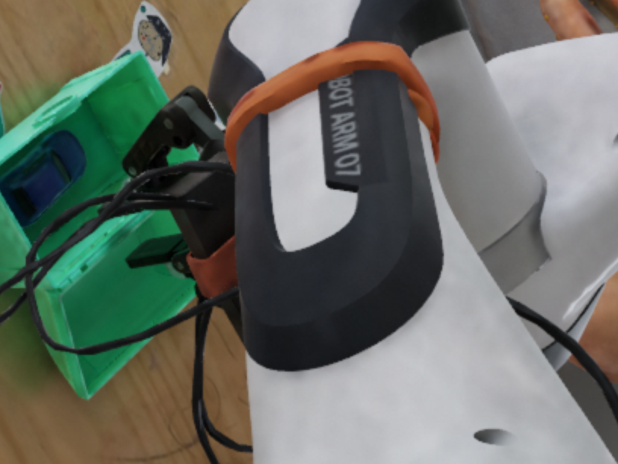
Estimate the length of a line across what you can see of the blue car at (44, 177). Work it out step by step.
Actual size ~ 3.1 cm
Edges: (24, 156), (61, 195)
Size in the image = sqrt((61 - 24)**2 + (195 - 156)**2) = 54 px
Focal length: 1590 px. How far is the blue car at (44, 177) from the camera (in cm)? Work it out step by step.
Distance from the camera = focal length * actual size / size in the image = 1590 * 3.1 / 54 = 91.3 cm
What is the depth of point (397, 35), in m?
0.540
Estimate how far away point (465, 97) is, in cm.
57.3
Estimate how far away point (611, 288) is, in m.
1.720
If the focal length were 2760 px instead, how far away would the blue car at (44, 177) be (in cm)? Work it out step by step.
Distance from the camera = focal length * actual size / size in the image = 2760 * 3.1 / 54 = 158.4 cm
